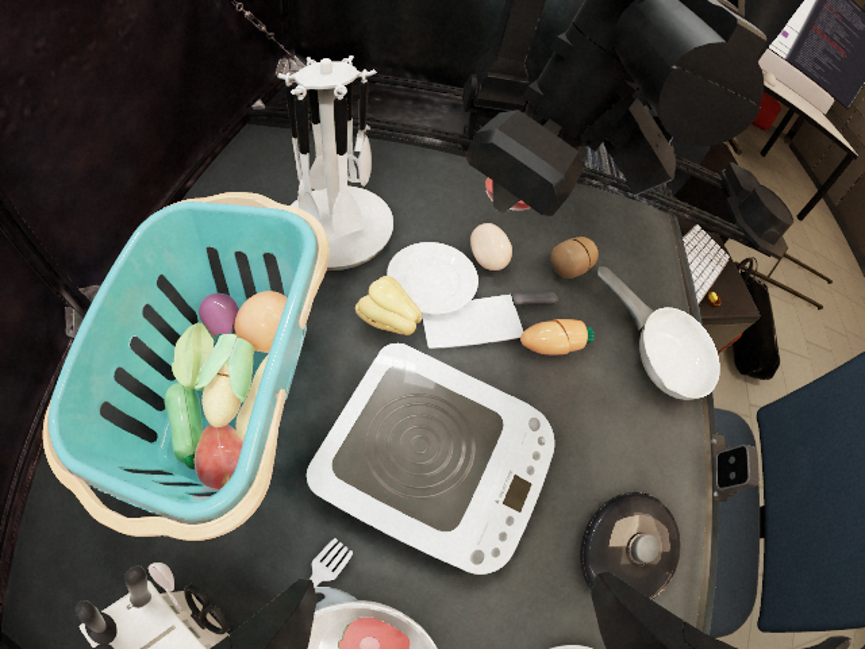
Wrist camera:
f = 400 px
Say whether I should move up or down, in my camera's view, to point at the white rectangular kitchen utensil at (452, 327).
Up.
side-to-side offset of the white fork at (316, 576) from fingertips
Give it in millimetres.
Left: 102 mm.
Which way is the white pan at (677, 369) from the gripper, left or right?
Right.
The teal basket at (291, 238) sits on which side of the fingers, left or right?
Left.
Determine whether point (585, 532) or the white square slab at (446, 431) is closer to the gripper's fingertip.
The white square slab.
Tell me whether the jaws would still fall short of the white fork at (316, 576) once pushed 210 mm along their axis.
No.
Is point (700, 590) within a radius of 900 mm around the gripper fingertips?
Yes.
